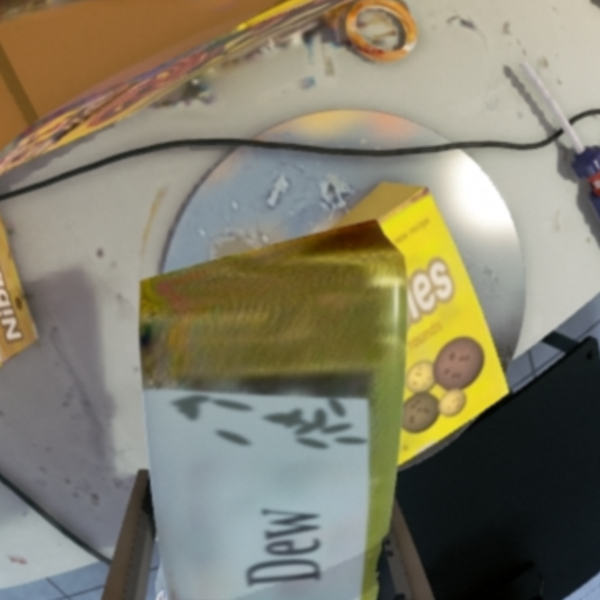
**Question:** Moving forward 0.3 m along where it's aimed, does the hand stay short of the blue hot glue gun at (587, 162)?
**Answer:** No

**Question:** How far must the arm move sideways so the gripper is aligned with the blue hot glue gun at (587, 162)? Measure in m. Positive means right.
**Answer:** 0.237

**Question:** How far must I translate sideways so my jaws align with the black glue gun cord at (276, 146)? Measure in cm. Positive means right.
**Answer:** 1.5

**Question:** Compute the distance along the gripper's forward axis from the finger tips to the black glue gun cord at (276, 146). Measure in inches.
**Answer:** 6.3

